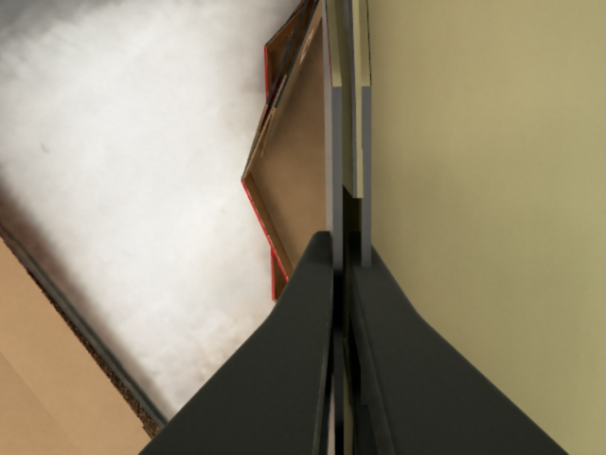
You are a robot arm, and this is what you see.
Weighing pixel column 287, row 335 against pixel column 186, row 384 for camera distance, the nearer is pixel column 287, row 335.
Weighing pixel column 365, row 257 against pixel column 2, row 57 for camera distance, the nearer is pixel column 365, row 257.
In this image, the depth of pixel column 51, row 261 is roughly 15 inches.
The estimated depth of pixel column 166, row 302 from the camera is 16 inches.
The depth of pixel column 275, row 17 is 15 inches.
The 3D distance between pixel column 166, row 302 and pixel column 365, row 257 comes to 13 inches.
